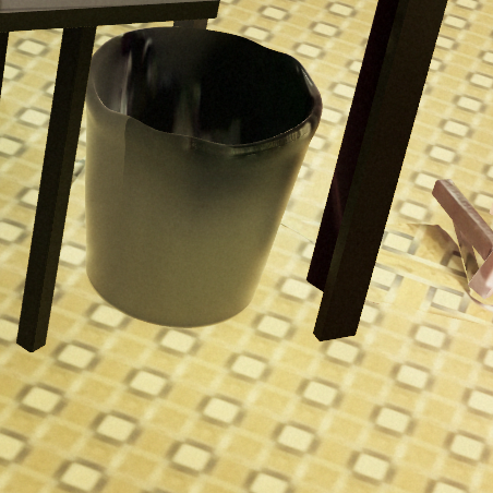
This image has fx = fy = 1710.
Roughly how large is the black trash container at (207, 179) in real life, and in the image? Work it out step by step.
Physical size ≈ 50.6 cm
Opposite edges: (166, 327), (216, 30)
Size in the image = √((216 - 166)² + (327 - 30)²) = 301 px
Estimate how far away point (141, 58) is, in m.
2.864
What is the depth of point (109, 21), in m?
2.372
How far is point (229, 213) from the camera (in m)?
2.664
